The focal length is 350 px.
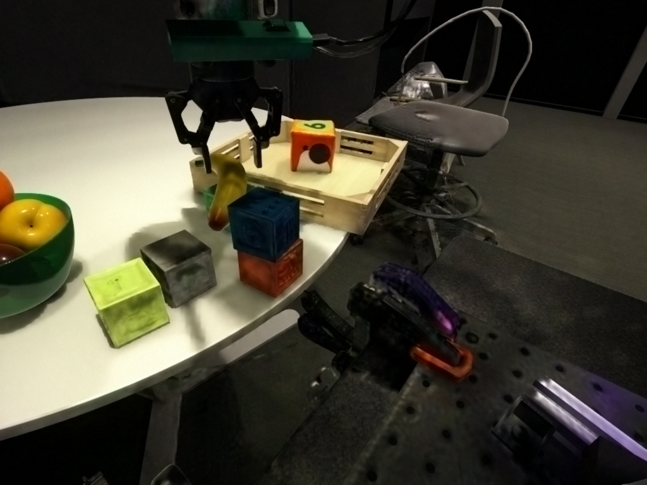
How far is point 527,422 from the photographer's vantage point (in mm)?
232

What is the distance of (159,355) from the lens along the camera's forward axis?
338 mm

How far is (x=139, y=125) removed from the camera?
84.4 centimetres

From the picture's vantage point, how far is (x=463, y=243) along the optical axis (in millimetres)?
426

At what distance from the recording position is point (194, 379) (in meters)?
1.10

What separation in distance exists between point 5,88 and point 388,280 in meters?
1.23

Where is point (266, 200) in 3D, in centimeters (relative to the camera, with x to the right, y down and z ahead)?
(-6.0, -4.5, 37.7)

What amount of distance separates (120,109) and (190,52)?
772 millimetres

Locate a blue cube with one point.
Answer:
(258, 213)

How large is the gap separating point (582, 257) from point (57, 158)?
2.13 metres

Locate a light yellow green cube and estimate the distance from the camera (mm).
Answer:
(139, 290), 332 mm

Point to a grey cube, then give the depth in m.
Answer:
(193,265), 0.379 m

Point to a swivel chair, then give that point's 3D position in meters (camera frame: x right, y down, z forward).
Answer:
(482,137), at (0.596, -0.395, 1.327)

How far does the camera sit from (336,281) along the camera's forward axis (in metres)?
1.53

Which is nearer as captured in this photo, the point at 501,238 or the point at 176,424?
the point at 176,424

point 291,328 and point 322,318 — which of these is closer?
point 322,318

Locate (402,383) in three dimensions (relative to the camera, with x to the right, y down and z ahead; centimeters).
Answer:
(6.1, 10.9, 27.2)

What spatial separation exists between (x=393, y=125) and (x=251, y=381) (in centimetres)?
108.3

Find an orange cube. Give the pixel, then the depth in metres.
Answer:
(258,279), 0.408 metres

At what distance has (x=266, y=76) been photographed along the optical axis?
6.448 feet

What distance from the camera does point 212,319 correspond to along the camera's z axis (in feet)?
1.24

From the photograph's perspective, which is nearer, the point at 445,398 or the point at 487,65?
the point at 445,398
